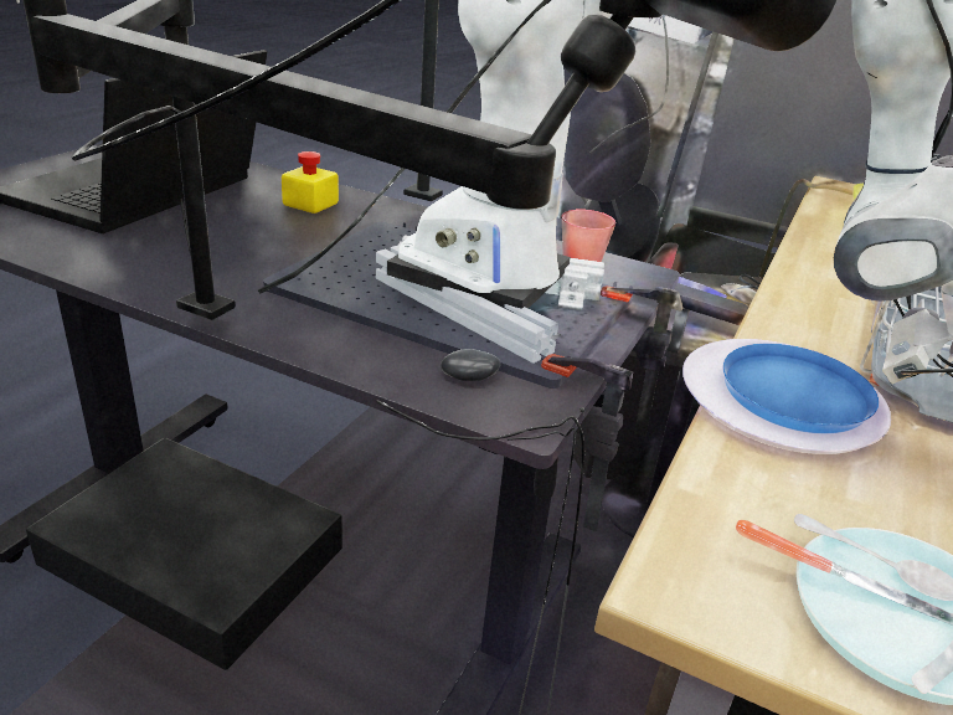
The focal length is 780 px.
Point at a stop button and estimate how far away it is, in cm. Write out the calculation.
Pixel: (319, 193)
Endpoints: (310, 151), (310, 212)
Size in the image = 212 - 151 = 61 px
Physical size ≈ 10.4 cm
Depth = focal length * physical size / size in the image = 780 * 10.4 / 61 = 133.0 cm
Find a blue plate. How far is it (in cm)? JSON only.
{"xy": [836, 394], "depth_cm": 98.3}
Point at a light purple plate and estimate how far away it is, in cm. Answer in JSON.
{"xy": [712, 394], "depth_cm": 96.9}
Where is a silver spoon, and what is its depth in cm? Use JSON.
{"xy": [926, 580], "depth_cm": 71.5}
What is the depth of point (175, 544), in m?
1.517
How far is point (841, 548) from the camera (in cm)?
74.2
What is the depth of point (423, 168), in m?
0.345
